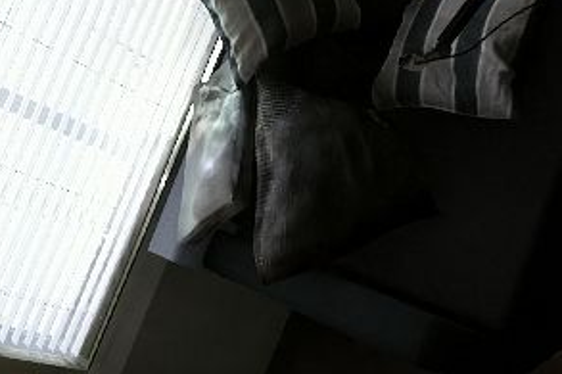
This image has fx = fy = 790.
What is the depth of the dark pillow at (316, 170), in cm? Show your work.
Actual size ≈ 51.4 cm
Edges: (276, 78), (352, 251)
Size in pixels = √((352 - 276)² + (251 - 78)²) = 189 px
Distance = focal length · actual size / size in pixels = 790 · 51.4 / 189 = 214.8 cm
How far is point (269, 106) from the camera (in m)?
2.130
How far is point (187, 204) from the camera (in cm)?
227.0
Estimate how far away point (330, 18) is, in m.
2.186
